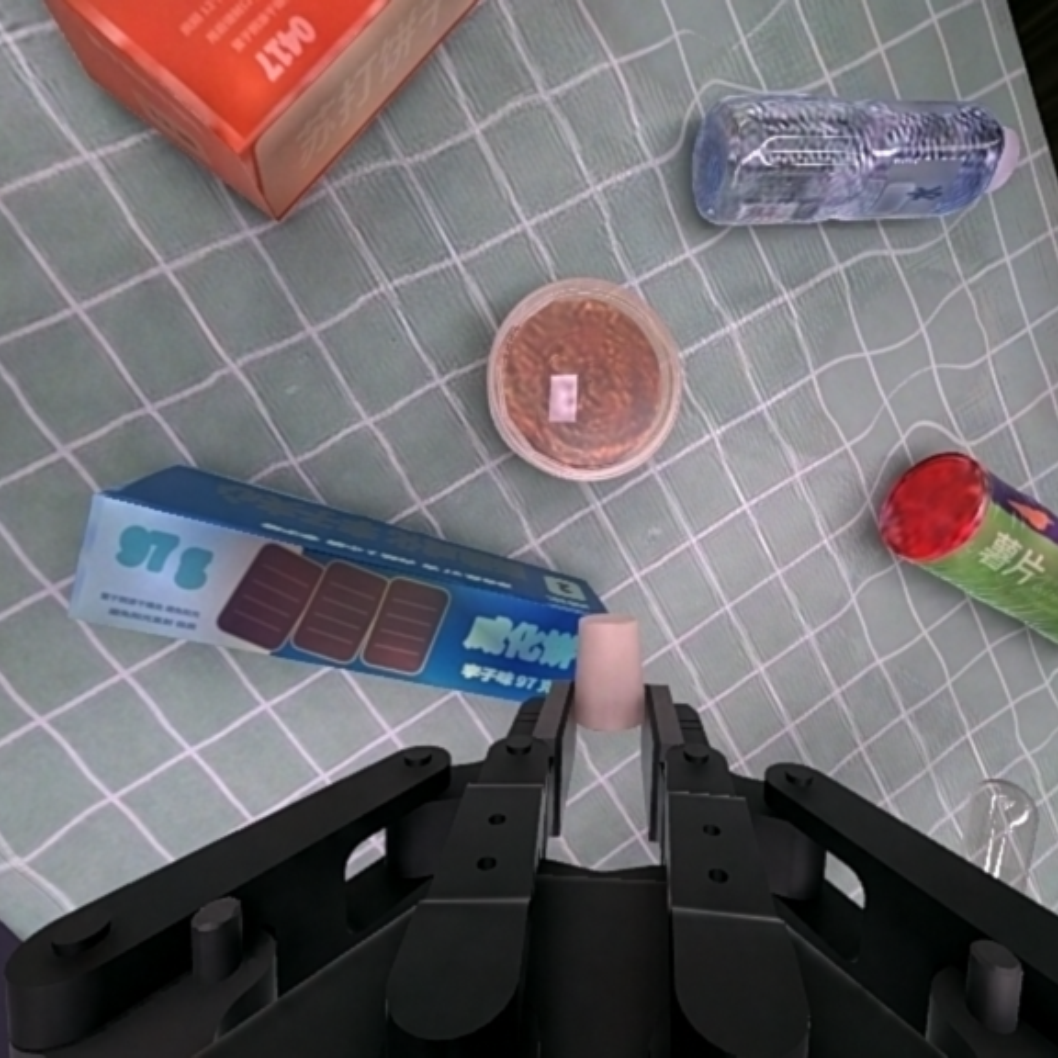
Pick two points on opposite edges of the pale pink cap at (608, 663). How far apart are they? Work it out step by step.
True size ≈ 2.9 cm
Edges: (608, 613), (608, 730)
Apparent size = 730 − 613 = 117 px
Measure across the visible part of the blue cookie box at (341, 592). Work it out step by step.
True size ≈ 7.2 cm
Edges: (328, 666), (356, 514)
Apparent size = √((356 − 328)² + (666 − 514)²) = 155 px
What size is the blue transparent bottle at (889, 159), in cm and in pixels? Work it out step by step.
True size ≈ 15.6 cm
Edges: (692, 159), (1000, 159)
Apparent size = 1000 − 692 = 308 px
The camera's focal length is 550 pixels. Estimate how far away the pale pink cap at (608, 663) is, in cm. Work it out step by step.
Distance = focal length × true size / apparent size = 550 × 2.9 / 117 = 13.6 cm
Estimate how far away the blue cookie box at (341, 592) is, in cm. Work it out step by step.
Distance = focal length × true size / apparent size = 550 × 7.2 / 155 = 25.5 cm
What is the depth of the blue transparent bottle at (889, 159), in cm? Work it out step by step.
Distance = focal length × true size / apparent size = 550 × 15.6 / 308 = 27.9 cm
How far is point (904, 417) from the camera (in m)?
0.344
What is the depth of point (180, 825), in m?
0.269
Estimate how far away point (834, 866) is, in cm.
37.6
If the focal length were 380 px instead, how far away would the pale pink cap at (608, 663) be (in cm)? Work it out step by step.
Distance = focal length × true size / apparent size = 380 × 2.9 / 117 = 9.4 cm
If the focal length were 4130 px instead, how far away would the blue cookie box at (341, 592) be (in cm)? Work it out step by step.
Distance = focal length × true size / apparent size = 4130 × 7.2 / 155 = 191.8 cm
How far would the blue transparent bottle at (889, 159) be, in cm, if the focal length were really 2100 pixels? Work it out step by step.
Distance = focal length × true size / apparent size = 2100 × 15.6 / 308 = 106.4 cm
